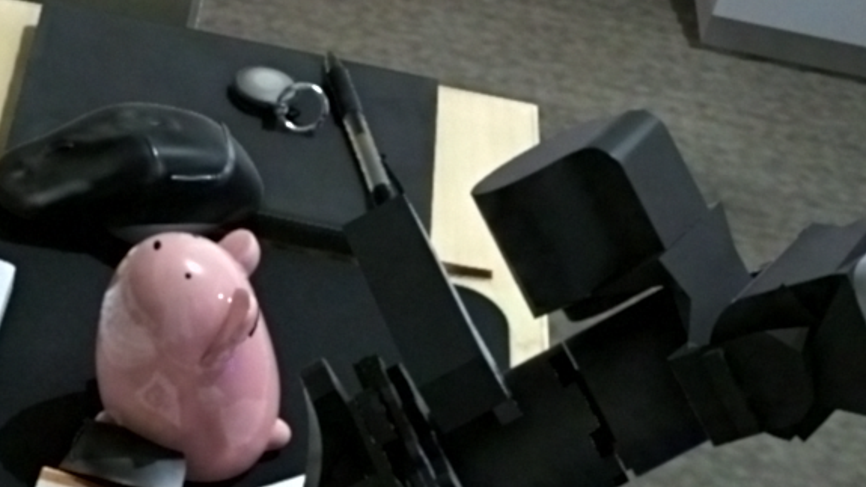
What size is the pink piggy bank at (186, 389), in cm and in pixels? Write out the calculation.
Actual span ≈ 11.3 cm
Opposite edges: (160, 233), (203, 482)
Span in pixels = √((203 − 160)² + (482 − 233)²) = 253 px
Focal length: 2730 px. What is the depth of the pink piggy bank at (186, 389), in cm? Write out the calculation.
Distance from the camera = focal length × actual span / span in pixels = 2730 × 11.3 / 253 = 121.9 cm
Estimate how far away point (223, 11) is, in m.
2.900
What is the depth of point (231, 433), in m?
1.166
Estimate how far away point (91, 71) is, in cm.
138.7
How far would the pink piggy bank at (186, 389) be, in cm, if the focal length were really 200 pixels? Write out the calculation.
Distance from the camera = focal length × actual span / span in pixels = 200 × 11.3 / 253 = 8.9 cm
